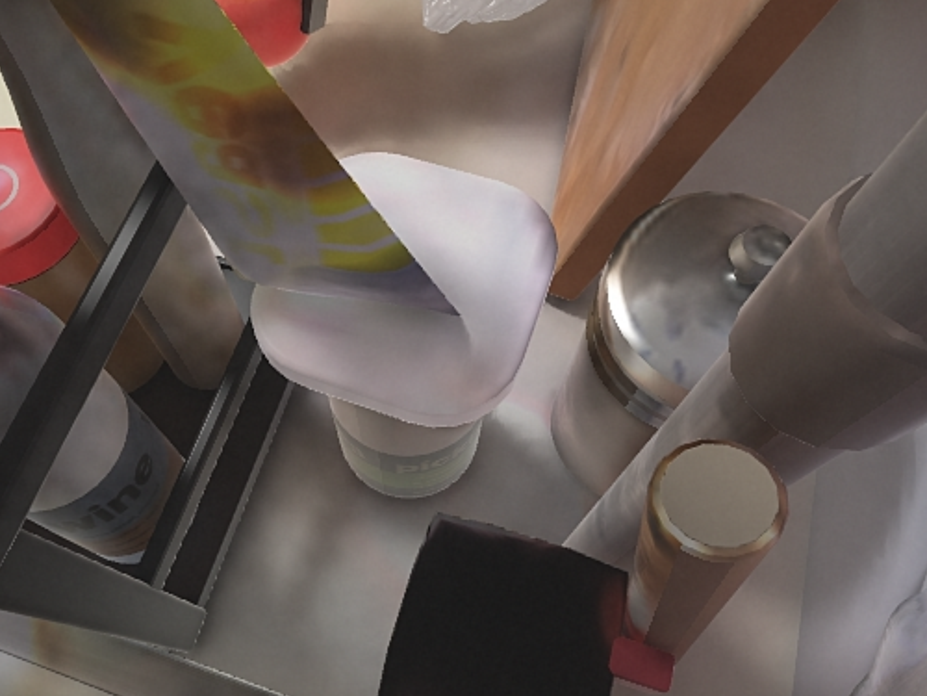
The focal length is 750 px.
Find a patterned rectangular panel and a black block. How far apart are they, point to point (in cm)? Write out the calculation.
Patterned rectangular panel: pixel (225, 158), depth ≈ 19.3 cm
Black block: pixel (542, 685), depth ≈ 22.4 cm
Offset in the image plane ≈ 17.3 cm
Depth offset = 22.4 - 19.3 = 3.1 cm
Straight-line distance = √(offset in the image plane² + depth offset²) = √(17.3² + 3.1²) = 17.6 cm
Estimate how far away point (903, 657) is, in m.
0.249
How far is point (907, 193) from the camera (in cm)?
10.4
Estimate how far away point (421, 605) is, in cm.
23.5
